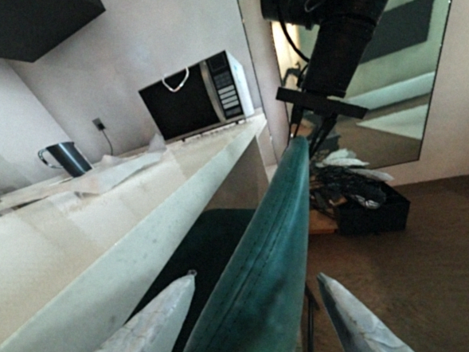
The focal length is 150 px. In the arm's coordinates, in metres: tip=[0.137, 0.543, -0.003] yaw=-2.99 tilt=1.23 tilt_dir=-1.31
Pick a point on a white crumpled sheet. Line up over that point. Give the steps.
White crumpled sheet: at (103, 181)
Where the gripper would land: (284, 341)
Gap right in the image ≈ -0.262 m
Gap up in the image ≈ 0.189 m
Image right, in the arm's axes = (cos(yaw), sin(yaw)) = (cos(-2.99), sin(-2.99)) = (-0.989, -0.151)
Image up, in the arm's axes = (-sin(yaw), cos(yaw)) = (0.151, -0.989)
Move = gap right * image right + gap up * image up = -0.262 * (-0.989, -0.151) + 0.189 * (0.151, -0.989) = (0.288, -0.147) m
New position = tip + move = (0.137, 0.543) + (0.288, -0.147) = (0.425, 0.396) m
Length of the move = sqrt(0.288^2 + (-0.147)^2) = 0.323 m
Lined up before moving (within 0.02 m)? 0.323 >= 0.02, so no
